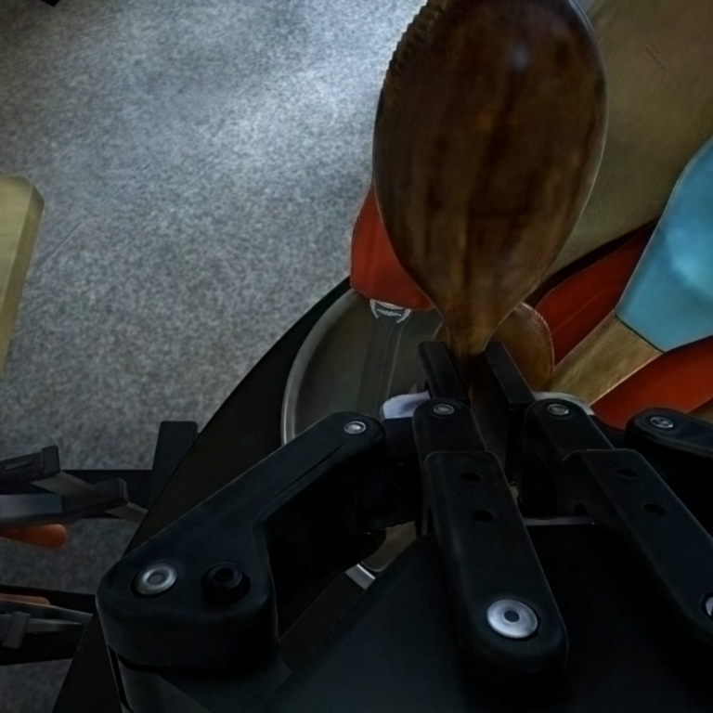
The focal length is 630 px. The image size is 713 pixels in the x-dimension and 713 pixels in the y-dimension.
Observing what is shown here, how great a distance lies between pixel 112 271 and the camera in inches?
52.46

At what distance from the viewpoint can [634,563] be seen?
8.1 centimetres

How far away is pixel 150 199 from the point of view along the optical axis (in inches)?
55.27

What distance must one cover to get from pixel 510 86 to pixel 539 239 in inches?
1.31

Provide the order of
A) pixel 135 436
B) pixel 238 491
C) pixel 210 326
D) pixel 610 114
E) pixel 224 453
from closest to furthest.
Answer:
pixel 238 491 < pixel 610 114 < pixel 224 453 < pixel 135 436 < pixel 210 326

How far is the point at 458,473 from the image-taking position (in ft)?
0.313

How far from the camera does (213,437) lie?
0.399m

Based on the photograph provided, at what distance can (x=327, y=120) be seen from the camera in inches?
58.23

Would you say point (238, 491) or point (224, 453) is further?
point (224, 453)

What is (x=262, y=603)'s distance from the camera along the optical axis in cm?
7.9

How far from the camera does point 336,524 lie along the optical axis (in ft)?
0.401

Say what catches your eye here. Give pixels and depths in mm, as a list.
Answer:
- wooden spoon (517, 96): 100 mm

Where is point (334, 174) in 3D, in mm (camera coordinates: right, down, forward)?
(-49, -411, 1417)

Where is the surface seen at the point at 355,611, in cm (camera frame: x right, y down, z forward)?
(0.0, 3.3, 8.2)

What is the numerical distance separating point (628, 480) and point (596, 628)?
0.081 feet

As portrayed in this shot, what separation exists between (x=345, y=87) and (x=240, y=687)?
159.6 centimetres

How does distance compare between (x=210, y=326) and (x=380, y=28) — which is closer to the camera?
(x=210, y=326)

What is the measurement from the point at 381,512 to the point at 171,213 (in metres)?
1.375
